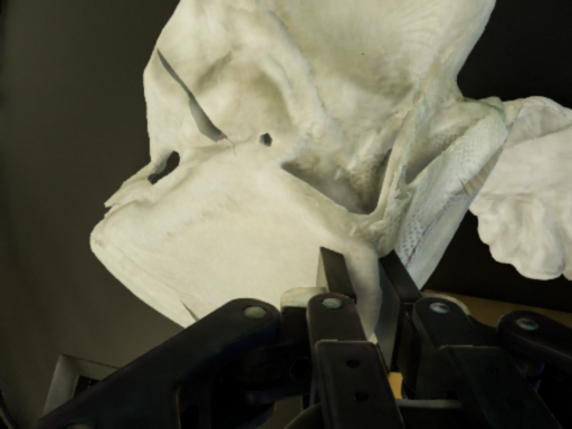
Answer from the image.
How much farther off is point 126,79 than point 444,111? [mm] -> Around 186 mm.
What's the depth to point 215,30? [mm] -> Around 162 mm.
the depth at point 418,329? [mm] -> Around 125 mm.
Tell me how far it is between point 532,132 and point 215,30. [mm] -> Around 265 mm.
